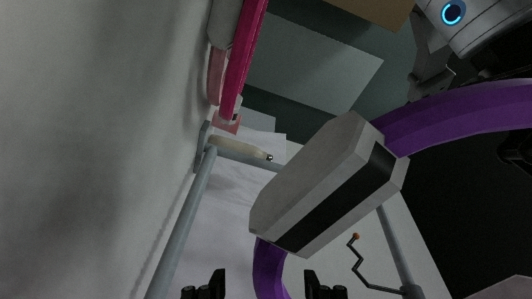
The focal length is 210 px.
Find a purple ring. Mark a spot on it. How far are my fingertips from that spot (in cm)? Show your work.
Where the fingertips would meet: at (264, 280), depth ≈ 15.5 cm
Purple ring: at (312, 214), depth ≈ 10.9 cm
Ahead = object depth - fingertip depth = 10.9 - 15.5 = -4.6 cm
Right of the fingertips ≈ 2.5 cm
Down from the fingertips ≈ -6.2 cm
Straight-line distance = sqrt(ahead^2 + right^2 + down^2) = sqrt((-4.6)^2 + 2.5^2 + (-6.2)^2) = 8.1 cm
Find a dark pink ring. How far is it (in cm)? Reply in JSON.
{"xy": [234, 97], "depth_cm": 31.3}
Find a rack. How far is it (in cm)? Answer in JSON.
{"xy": [154, 291], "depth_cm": 28.7}
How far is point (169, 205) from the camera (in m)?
0.38
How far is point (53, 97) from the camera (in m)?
0.09
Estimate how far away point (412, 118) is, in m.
0.10
